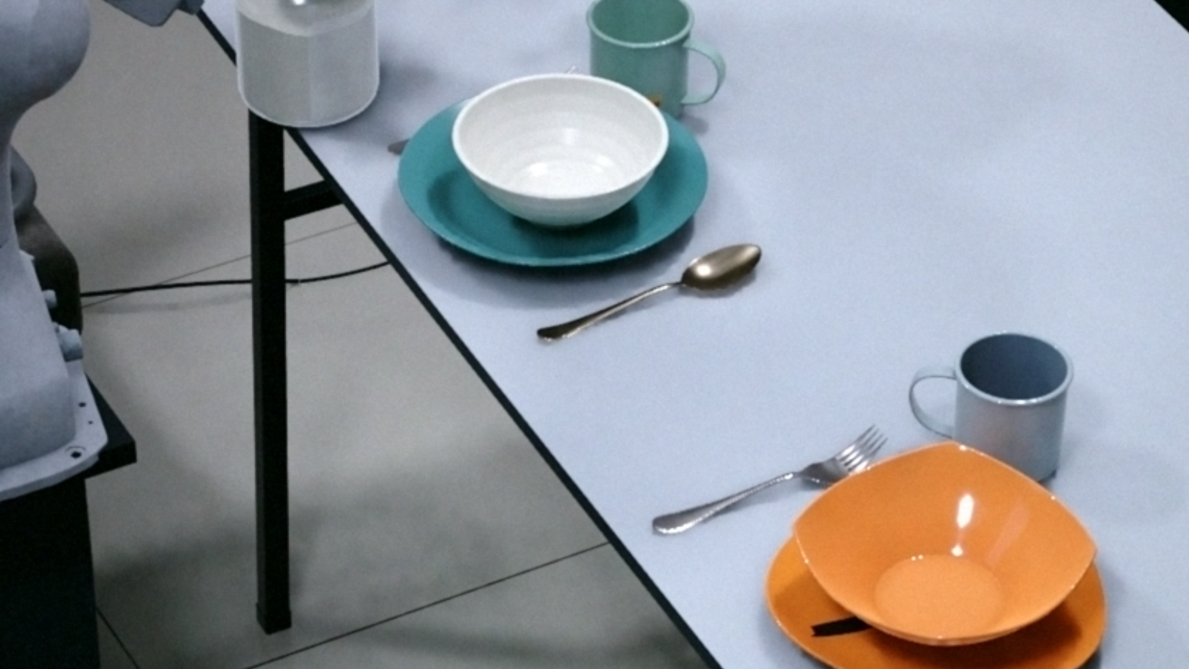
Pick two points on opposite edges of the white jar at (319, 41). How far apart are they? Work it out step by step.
Real size: about 11.5 cm
Edges: (235, 45), (377, 39)
Size in the image = sqrt((377 - 235)^2 + (45 - 39)^2) = 142 px
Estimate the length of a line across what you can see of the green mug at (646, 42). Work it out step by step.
Real size: about 12.6 cm
Edges: (586, 12), (723, 80)
Size in the image = sqrt((723 - 586)^2 + (80 - 12)^2) = 153 px
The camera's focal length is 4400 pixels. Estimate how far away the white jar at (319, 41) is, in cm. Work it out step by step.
Distance from the camera = focal length * real size / size in the image = 4400 * 11.5 / 142 = 356.3 cm
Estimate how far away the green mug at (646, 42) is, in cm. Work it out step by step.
Distance from the camera = focal length * real size / size in the image = 4400 * 12.6 / 153 = 362.4 cm
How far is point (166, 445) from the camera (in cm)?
445.5
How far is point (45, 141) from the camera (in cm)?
486.1
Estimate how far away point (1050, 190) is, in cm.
355.5
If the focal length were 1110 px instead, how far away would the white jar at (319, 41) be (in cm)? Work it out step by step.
Distance from the camera = focal length * real size / size in the image = 1110 * 11.5 / 142 = 89.9 cm
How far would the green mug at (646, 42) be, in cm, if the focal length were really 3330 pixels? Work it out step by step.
Distance from the camera = focal length * real size / size in the image = 3330 * 12.6 / 153 = 274.2 cm
